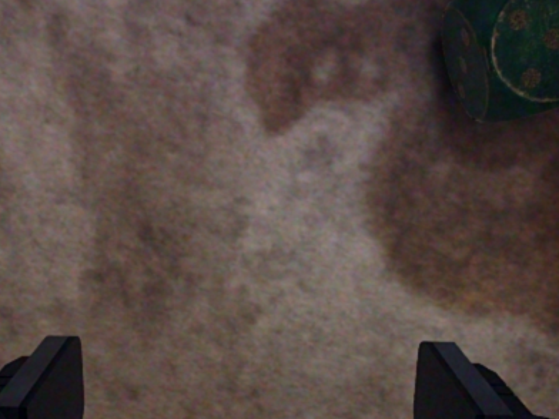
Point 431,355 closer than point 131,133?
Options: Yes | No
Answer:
Yes
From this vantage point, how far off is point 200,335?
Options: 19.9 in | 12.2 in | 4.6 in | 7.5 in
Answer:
12.2 in
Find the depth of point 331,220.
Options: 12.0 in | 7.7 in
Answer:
12.0 in
